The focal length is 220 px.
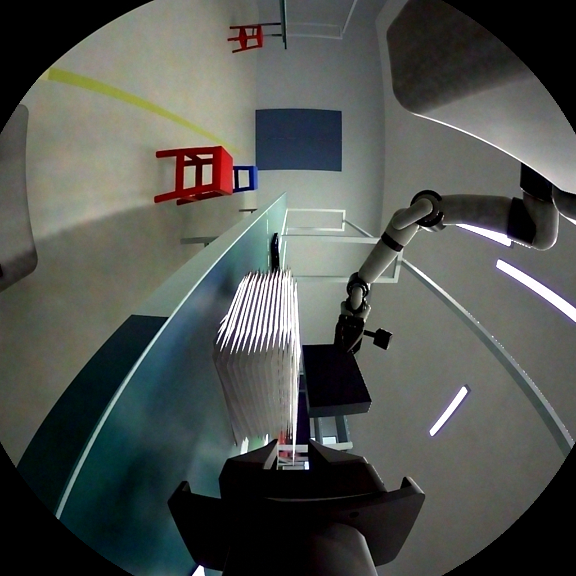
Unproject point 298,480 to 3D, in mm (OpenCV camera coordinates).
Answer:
(4, 82, 71)

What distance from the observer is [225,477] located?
70mm

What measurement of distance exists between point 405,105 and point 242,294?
220 mm

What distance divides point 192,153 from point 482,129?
1430 millimetres

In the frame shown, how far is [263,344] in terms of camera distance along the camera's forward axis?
0.17m

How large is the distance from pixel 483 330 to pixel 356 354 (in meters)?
0.77

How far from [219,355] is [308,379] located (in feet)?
0.88

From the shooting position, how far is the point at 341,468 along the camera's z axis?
0.249 feet

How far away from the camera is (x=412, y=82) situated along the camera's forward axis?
0.08 meters

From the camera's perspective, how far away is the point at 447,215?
37.2cm

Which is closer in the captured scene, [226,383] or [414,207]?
[226,383]

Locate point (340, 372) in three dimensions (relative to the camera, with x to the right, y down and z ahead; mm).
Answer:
(99, 160, 399)

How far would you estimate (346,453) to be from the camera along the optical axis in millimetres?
94

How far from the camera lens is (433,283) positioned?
47.19 inches

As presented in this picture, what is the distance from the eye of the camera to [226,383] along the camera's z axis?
0.17 metres

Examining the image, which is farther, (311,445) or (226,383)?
(226,383)

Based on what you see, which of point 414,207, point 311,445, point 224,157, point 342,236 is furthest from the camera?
point 342,236
